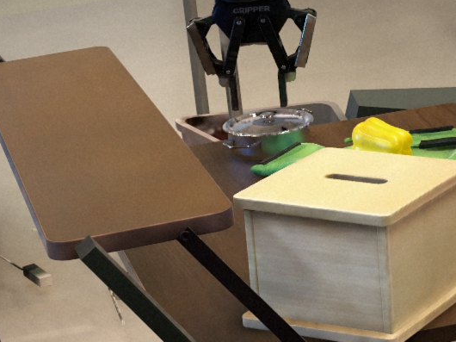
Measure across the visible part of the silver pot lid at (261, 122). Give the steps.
Actual size ≈ 9.9 cm
Opposite edges: (226, 122), (312, 122)
Size in the image = 312 - 226 = 86 px
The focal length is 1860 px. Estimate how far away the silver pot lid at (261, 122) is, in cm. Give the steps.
Distance from the camera = focal length · actual size / size in the image = 1860 · 9.9 / 86 = 214.1 cm
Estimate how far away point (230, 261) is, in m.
1.710
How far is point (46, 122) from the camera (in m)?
1.751
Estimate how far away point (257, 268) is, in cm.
153.9
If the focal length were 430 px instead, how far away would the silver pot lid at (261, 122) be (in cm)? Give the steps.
Distance from the camera = focal length · actual size / size in the image = 430 · 9.9 / 86 = 49.5 cm
